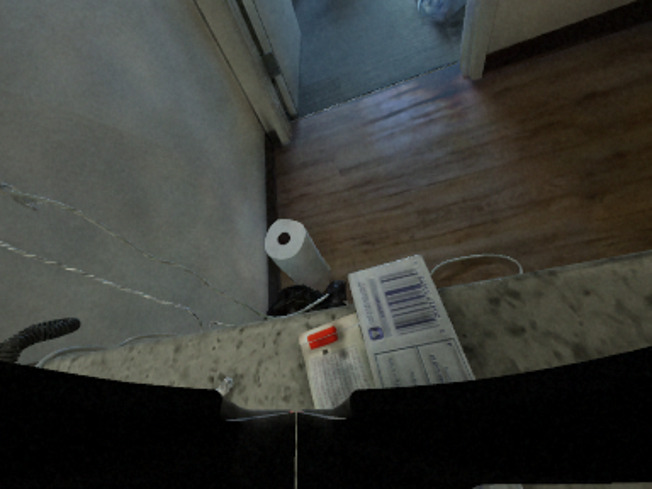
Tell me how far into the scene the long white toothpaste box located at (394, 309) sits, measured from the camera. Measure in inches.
The camera is 4.8 inches from the long white toothpaste box located at (394, 309).
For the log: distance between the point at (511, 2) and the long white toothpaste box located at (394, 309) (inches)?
Straight line: 61.8 inches.
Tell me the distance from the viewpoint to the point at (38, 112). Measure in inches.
Estimated at 14.3 inches.
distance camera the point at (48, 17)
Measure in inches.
Close to 16.2 inches.
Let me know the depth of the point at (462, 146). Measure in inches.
Close to 49.1 inches.
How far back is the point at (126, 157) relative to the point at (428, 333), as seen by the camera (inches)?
by 15.5 inches
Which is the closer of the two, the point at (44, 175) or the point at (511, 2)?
The point at (44, 175), by the look of it.
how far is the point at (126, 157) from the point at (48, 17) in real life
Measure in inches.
Just about 8.9 inches.
